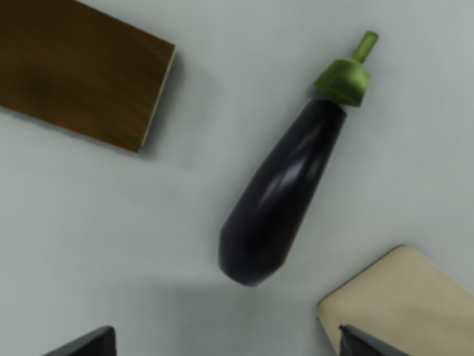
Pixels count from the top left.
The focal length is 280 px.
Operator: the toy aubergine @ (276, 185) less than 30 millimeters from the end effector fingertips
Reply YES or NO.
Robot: NO.
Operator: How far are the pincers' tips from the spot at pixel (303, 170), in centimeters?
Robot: 9.4 centimeters.
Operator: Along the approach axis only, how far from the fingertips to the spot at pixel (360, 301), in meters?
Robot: 0.104 meters.
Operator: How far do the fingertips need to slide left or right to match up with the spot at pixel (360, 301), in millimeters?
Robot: 101 millimeters to the right.
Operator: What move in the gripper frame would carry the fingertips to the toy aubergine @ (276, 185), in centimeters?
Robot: 2.8 centimeters to the right / 5.3 centimeters up / 5.6 centimeters forward.
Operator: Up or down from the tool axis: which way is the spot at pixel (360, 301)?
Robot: Down.
